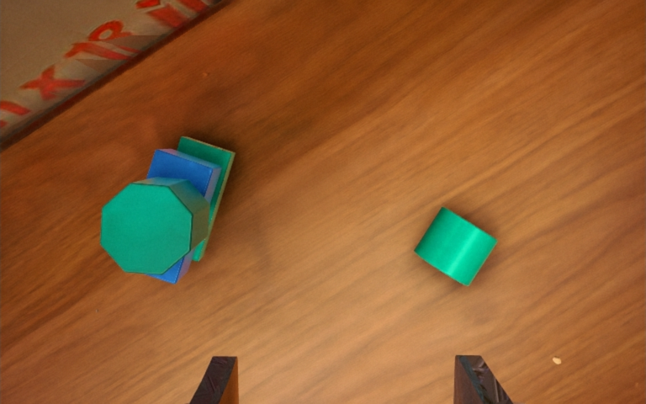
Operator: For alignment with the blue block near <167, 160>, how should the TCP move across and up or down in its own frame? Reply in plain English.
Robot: The alignment correction needed for the blue block near <167, 160> in the gripper's frame is 8.1 cm left and 5.9 cm up.
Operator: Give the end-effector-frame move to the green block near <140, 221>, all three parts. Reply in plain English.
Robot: Move the gripper 8.2 cm left, 3.6 cm up and 7.0 cm forward.
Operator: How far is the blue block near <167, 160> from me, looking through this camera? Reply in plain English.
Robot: Depth: 28.2 cm.
